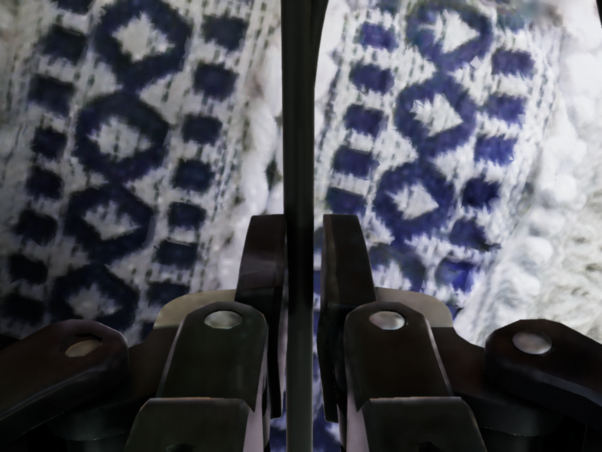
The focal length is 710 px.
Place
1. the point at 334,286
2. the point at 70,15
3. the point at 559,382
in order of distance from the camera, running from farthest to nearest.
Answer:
the point at 70,15 > the point at 334,286 > the point at 559,382

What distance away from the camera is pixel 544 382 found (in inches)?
3.41

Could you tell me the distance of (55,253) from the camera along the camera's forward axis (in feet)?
1.118

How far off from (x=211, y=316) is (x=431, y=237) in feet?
0.896

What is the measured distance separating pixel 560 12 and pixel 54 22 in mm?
238

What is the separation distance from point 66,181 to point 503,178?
0.692 ft

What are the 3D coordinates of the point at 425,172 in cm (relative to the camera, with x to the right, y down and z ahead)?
(6.2, -2.7, 35.3)

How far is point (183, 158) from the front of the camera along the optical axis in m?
0.334

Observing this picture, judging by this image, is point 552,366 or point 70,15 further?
point 70,15

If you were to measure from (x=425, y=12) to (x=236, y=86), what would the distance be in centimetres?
9.8

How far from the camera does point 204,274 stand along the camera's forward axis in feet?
1.158

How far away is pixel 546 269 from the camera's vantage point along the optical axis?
0.376 meters

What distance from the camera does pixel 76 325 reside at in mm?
97

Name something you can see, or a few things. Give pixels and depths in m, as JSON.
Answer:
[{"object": "dark clothes hanger", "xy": [301, 69], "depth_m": 0.123}]

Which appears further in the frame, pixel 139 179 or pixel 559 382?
pixel 139 179

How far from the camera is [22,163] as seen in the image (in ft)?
1.075

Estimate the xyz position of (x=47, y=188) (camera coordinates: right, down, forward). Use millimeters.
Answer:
(-120, -18, 337)

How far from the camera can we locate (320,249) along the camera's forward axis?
14.14 inches
